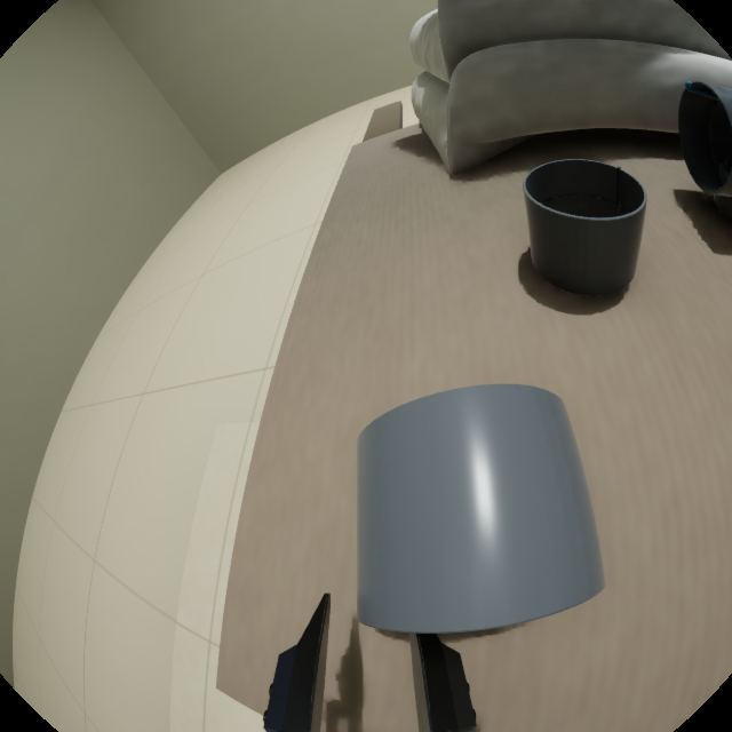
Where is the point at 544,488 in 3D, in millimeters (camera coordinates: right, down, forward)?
(50, 34, 78)

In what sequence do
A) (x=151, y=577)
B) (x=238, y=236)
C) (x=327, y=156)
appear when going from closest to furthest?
(x=151, y=577) < (x=238, y=236) < (x=327, y=156)

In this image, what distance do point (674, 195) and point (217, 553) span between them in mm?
694

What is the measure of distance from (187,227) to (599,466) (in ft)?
6.541

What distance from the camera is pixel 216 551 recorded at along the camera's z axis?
1.213ft

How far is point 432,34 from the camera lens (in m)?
0.280

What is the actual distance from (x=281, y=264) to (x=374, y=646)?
725 mm

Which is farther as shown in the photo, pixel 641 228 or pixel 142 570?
pixel 142 570

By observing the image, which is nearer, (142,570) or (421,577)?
(421,577)

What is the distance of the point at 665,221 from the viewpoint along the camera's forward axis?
19.0cm

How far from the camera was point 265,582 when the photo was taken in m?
0.176

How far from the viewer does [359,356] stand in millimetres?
251

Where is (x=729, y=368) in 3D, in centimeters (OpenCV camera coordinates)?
(23.0, 0.2, 11.7)

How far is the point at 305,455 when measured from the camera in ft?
0.724

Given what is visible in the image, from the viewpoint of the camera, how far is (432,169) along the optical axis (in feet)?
1.259

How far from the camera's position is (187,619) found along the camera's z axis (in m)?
0.321

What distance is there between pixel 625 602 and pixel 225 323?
758 mm
